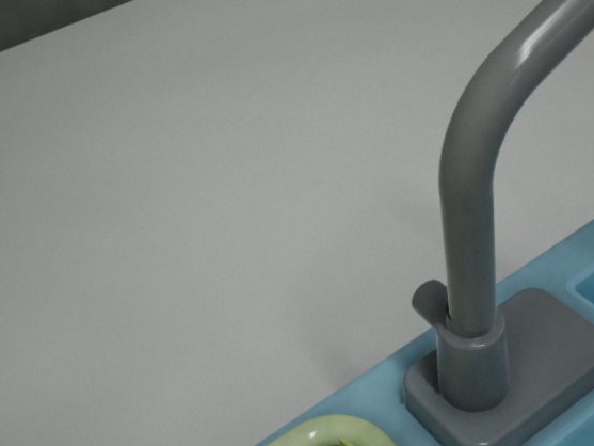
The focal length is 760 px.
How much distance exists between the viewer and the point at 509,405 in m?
0.298

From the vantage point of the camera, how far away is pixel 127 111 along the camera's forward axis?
2.433 feet

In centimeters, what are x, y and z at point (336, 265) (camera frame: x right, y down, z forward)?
(2.8, 3.0, 53.5)

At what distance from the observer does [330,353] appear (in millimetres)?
479

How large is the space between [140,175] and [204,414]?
0.263 m

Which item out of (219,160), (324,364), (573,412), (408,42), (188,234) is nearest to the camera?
(573,412)

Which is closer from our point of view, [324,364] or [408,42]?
[324,364]

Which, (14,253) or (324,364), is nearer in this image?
(324,364)

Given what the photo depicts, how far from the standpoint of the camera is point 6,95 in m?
0.810

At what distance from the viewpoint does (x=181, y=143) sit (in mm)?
684

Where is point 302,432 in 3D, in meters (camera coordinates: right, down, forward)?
(0.002, 0.087, 0.316)

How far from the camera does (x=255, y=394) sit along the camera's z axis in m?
0.467

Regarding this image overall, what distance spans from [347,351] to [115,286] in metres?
0.187

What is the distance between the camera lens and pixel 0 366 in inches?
20.66

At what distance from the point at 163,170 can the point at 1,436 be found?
261 millimetres

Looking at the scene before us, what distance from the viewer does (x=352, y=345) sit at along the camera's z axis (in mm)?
480

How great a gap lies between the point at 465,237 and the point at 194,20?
681 millimetres
